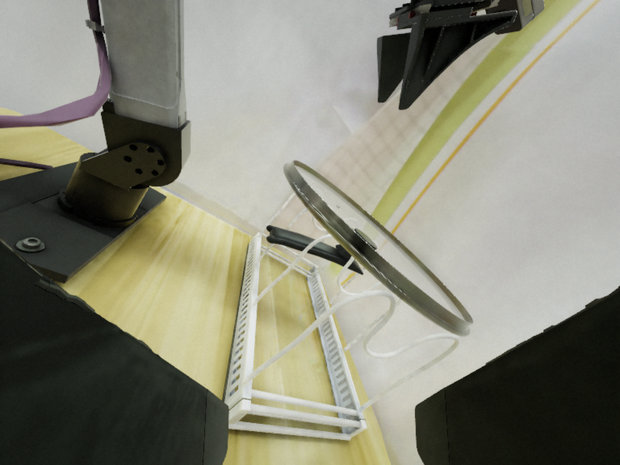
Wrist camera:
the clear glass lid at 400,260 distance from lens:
345 millimeters
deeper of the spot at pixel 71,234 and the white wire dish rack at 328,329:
the white wire dish rack at 328,329
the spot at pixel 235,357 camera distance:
234 millimeters
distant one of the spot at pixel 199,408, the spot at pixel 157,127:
the spot at pixel 157,127
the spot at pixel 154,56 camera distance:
181 millimeters
